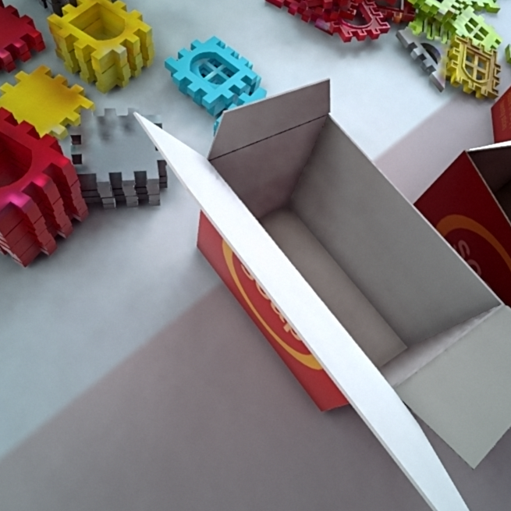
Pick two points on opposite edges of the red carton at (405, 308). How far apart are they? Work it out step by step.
Physical span ≈ 10.5 cm
Opposite edges: (306, 392), (463, 260)
Span in pixels = sqrt((463 - 306)^2 + (392 - 260)^2) = 205 px
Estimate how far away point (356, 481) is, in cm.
23.0
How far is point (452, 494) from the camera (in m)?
0.118
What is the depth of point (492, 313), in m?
0.187
